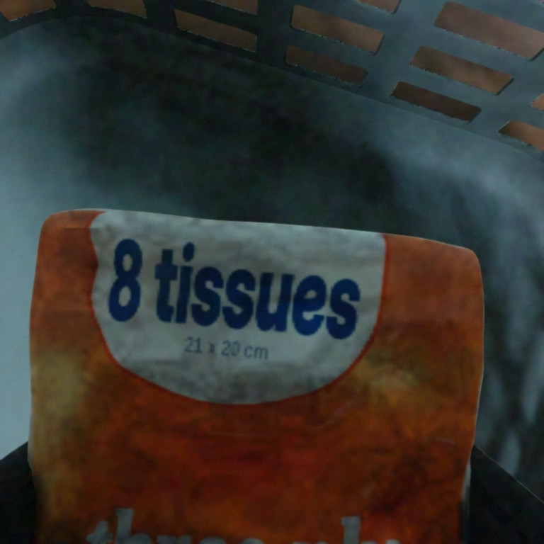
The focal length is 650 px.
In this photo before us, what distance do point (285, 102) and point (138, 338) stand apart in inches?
6.48

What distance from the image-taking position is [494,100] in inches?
7.27

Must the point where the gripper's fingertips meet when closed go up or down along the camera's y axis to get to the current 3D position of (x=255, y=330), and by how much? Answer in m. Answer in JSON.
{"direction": "up", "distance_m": 0.024}

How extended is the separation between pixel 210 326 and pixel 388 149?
0.547 ft

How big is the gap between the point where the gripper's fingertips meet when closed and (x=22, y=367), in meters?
0.152

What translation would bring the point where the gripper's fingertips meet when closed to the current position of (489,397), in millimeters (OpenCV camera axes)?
(78, 13, 130)

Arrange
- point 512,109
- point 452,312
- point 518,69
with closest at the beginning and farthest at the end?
point 452,312 < point 518,69 < point 512,109

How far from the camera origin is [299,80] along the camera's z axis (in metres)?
0.213

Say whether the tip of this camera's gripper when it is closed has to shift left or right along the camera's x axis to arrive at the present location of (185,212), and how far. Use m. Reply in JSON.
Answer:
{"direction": "left", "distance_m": 0.027}

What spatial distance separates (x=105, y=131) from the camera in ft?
0.736

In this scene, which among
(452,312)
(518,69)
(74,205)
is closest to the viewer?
(452,312)

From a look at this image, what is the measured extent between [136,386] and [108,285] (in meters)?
0.012

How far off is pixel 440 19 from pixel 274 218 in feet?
0.357

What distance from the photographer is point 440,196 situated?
22.6cm

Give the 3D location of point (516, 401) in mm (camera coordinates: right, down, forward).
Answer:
(85, 45, 225)

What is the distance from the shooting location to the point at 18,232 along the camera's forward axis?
8.77 inches

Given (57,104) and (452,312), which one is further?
(57,104)

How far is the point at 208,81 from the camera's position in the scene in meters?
0.223

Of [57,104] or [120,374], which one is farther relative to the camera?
[57,104]

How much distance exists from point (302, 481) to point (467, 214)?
172mm

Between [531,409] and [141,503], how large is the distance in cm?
18.4

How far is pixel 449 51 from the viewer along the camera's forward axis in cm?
16.7

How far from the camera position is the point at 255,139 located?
225 mm

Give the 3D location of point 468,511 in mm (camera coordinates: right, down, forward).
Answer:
(23, 28, 77)

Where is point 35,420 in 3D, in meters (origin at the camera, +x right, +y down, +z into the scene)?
(-0.029, 0.018, 0.078)

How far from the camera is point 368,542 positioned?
7.3cm

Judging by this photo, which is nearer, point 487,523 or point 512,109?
point 487,523
